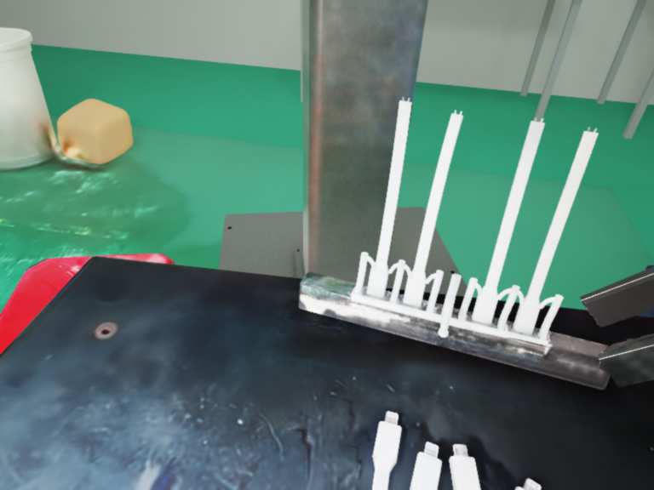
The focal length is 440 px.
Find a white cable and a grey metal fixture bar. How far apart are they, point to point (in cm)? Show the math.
White cable: pixel (511, 214), depth ≈ 23.0 cm
Grey metal fixture bar: pixel (572, 362), depth ≈ 23.5 cm
Gap across the image ≈ 8.7 cm
Depth gap = 23.5 - 23.0 = 0.5 cm
Total distance = sqrt(gap across the image^2 + depth gap^2) = sqrt(8.7^2 + 0.5^2) = 8.7 cm
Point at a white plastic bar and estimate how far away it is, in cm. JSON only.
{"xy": [355, 298], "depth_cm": 26.1}
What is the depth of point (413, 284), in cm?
25.7
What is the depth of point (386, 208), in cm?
25.1
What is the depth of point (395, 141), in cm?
23.6
